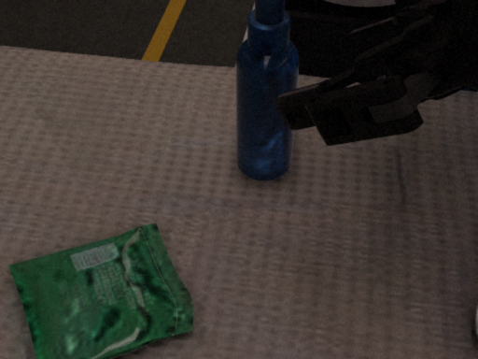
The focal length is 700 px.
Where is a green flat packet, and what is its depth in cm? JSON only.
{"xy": [65, 291], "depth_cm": 43.6}
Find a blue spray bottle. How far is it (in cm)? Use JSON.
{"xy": [271, 54], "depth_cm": 43.5}
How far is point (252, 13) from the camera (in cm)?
43.3
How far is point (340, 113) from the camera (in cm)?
36.0
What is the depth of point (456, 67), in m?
0.32
